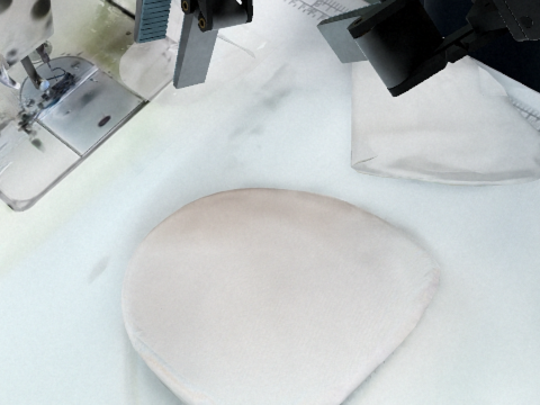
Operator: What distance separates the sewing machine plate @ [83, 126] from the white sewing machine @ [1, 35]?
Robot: ~4 in.
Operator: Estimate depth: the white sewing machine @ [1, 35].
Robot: ~22 in.
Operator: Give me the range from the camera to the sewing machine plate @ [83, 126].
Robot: ~25 in.
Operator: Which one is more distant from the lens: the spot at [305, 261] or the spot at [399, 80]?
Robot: The spot at [305, 261].
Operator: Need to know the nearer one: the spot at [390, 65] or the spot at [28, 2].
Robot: The spot at [390, 65].
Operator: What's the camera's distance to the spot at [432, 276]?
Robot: ~21 in.
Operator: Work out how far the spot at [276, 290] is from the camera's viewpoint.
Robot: ~20 in.
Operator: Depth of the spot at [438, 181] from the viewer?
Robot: ~22 in.
